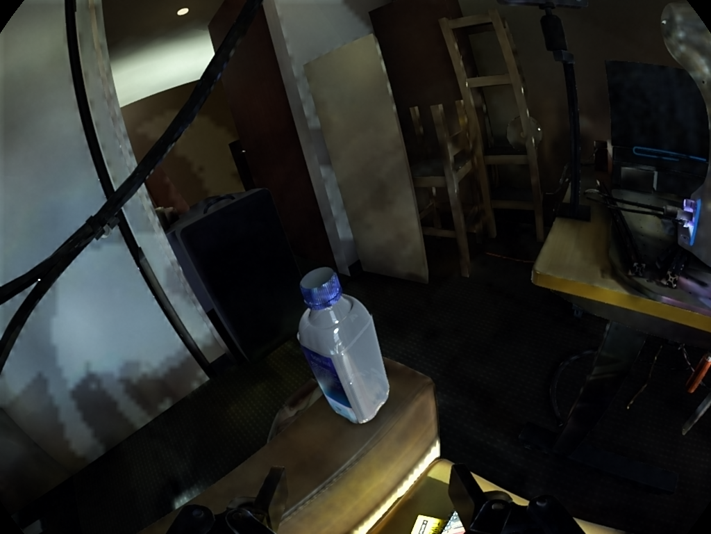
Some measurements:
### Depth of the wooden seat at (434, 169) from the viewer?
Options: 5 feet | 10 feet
5 feet

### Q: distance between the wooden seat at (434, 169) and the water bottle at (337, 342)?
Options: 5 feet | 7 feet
5 feet

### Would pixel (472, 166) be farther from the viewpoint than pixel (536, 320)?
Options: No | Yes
Yes

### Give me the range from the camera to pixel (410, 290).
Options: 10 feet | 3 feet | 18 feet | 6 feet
6 feet

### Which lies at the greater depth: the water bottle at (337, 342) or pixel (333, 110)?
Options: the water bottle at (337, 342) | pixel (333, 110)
pixel (333, 110)

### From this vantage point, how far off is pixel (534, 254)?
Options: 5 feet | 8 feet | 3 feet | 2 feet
5 feet

